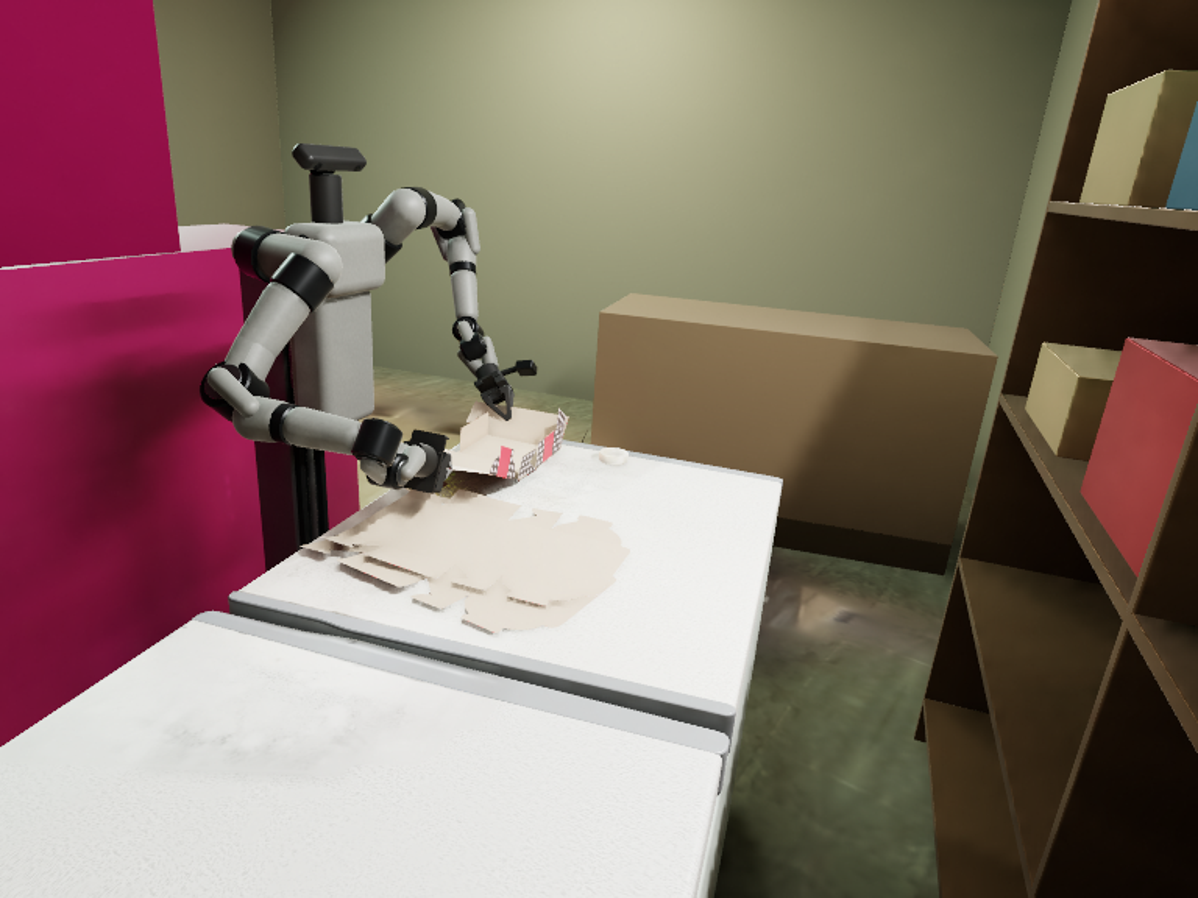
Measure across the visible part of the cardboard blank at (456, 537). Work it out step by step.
Actual span ≈ 43.8 cm
Endpoints: (366, 518), (615, 571)
Apparent span = √((615 - 366)² + (571 - 518)²) = 255 px
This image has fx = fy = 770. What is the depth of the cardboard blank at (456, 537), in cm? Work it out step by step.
Distance from the camera = focal length · actual span / apparent span = 770 · 43.8 / 255 = 132.3 cm
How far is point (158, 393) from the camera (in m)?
1.898
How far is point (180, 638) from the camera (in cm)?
97.2
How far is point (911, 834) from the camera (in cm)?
184.6
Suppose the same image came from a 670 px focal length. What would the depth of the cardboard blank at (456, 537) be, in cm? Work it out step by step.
Distance from the camera = focal length · actual span / apparent span = 670 · 43.8 / 255 = 115.1 cm
